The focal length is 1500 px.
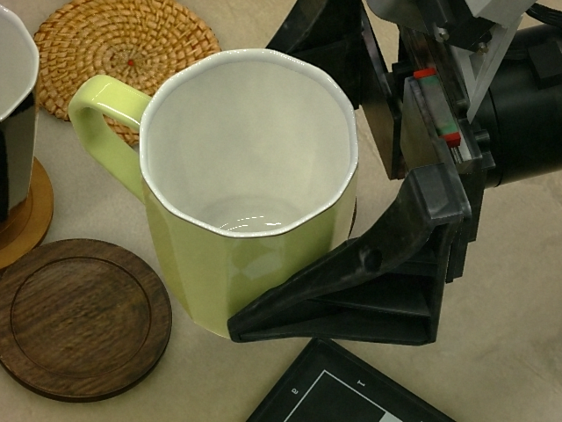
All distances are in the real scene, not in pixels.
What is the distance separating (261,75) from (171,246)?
0.253 feet

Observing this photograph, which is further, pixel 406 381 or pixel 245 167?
pixel 406 381

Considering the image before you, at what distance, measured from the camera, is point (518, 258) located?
802 millimetres

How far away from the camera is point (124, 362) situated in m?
0.732

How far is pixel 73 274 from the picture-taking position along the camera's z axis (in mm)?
756

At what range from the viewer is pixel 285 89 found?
1.932ft

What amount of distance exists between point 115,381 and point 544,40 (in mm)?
280

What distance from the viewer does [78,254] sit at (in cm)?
76.2

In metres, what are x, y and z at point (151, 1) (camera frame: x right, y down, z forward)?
(-0.074, -0.120, 0.864)

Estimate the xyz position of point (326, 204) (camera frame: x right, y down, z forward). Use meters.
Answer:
(0.016, -0.002, 0.542)

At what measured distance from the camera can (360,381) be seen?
2.377ft

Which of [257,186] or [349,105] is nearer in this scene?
[349,105]

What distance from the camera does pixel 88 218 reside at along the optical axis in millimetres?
784

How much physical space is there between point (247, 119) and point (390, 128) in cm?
5.9

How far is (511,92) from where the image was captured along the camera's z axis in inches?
21.89

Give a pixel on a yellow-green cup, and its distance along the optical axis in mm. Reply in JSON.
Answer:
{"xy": [249, 124], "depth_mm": 613}

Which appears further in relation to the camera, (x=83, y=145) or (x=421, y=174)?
(x=83, y=145)

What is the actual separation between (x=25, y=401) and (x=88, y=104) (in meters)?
0.201
